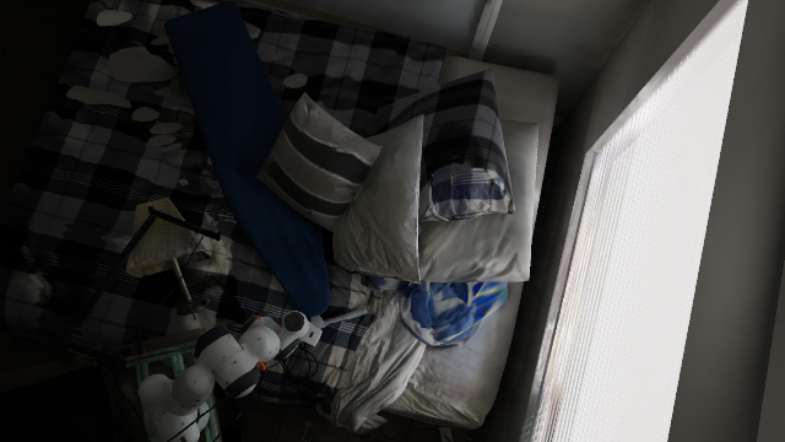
What's the actual width of the gray striped pillow at 318,146? In centimeters, please. No need to be exact. Tell me briefly.
=> roughly 35 cm
how far is it the white sheet at 394,343 to the gray striped pillow at 318,146
In centimeters, please. No need to be exact. Tell me briefly.
=> Best guess: 79 cm.
